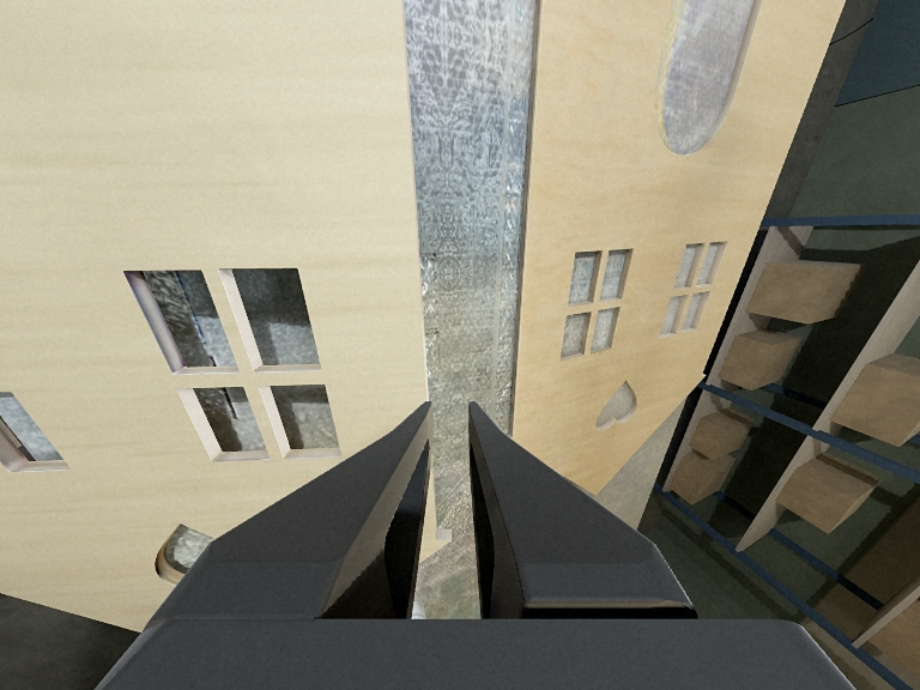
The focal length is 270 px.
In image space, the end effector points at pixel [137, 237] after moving up.
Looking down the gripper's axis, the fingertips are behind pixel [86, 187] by 13 cm.
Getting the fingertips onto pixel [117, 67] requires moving 21 cm left, 16 cm up and 13 cm forward.
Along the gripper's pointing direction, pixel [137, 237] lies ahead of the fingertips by 13 cm.
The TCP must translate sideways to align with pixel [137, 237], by 24 cm left.
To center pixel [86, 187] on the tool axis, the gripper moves 26 cm left and 9 cm up.
